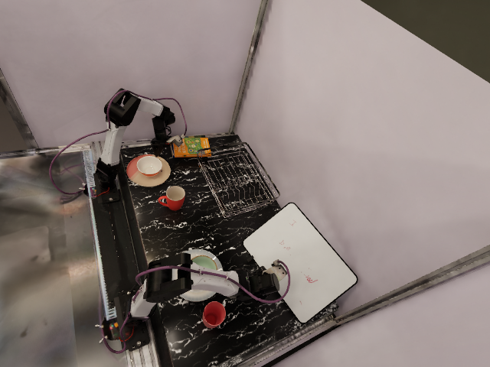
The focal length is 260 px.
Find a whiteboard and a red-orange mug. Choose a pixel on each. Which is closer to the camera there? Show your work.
Whiteboard: at (315, 272), depth ≈ 109.5 cm
Red-orange mug: at (174, 192), depth ≈ 124.7 cm
Comparison: 109.5 < 124.7
Answer: whiteboard
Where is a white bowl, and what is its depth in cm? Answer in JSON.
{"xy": [146, 163], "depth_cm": 135.1}
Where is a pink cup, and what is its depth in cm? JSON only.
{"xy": [212, 310], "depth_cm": 99.9}
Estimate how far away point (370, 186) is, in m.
0.925
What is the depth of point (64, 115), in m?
1.230
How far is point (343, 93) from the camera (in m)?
0.947
